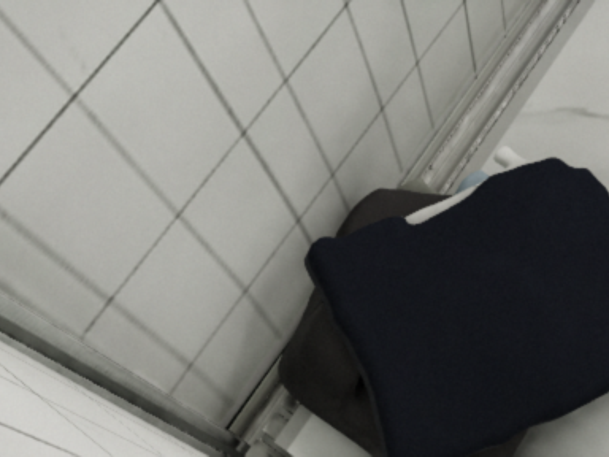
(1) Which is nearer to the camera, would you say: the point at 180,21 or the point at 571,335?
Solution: The point at 180,21
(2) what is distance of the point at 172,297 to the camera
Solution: Around 30.4in
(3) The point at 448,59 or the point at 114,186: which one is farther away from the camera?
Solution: The point at 448,59
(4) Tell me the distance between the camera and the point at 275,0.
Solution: Around 26.7in
